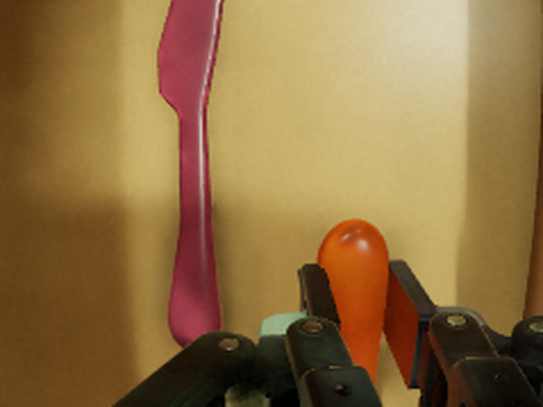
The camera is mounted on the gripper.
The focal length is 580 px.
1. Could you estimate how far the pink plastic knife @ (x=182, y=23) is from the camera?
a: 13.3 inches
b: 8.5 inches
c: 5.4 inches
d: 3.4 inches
b: 8.5 inches
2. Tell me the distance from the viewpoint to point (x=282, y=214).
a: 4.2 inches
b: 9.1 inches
b: 9.1 inches
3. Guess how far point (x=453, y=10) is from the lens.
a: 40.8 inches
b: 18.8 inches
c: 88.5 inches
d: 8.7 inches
d: 8.7 inches
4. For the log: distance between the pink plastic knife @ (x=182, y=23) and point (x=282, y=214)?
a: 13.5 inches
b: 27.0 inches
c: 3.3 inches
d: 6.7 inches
c: 3.3 inches
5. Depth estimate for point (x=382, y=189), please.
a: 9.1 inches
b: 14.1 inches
a: 9.1 inches
